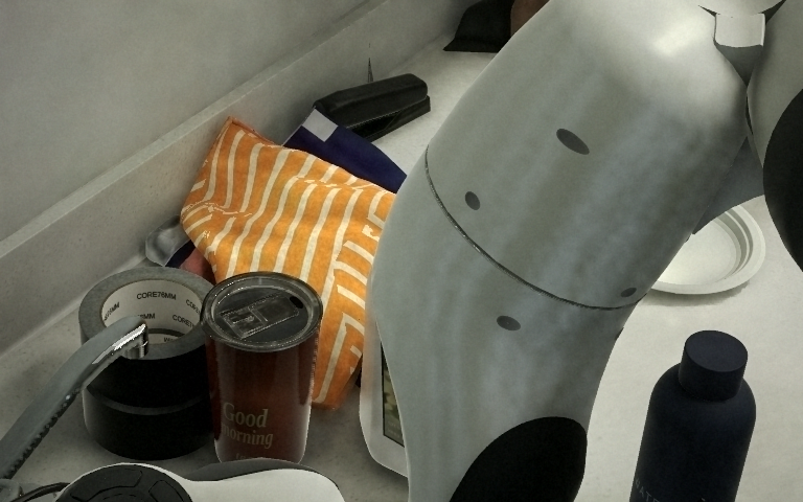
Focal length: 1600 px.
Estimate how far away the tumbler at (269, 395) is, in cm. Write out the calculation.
True span: about 7.7 cm
Opposite edges: (210, 401), (312, 392)
Span in pixels = sqrt((312 - 210)^2 + (401 - 392)^2) = 102 px
Distance from the camera = focal length * true span / span in pixels = 1600 * 7.7 / 102 = 120.8 cm
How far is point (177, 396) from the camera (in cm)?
122.5
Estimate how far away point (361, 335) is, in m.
1.327
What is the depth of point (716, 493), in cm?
109.1
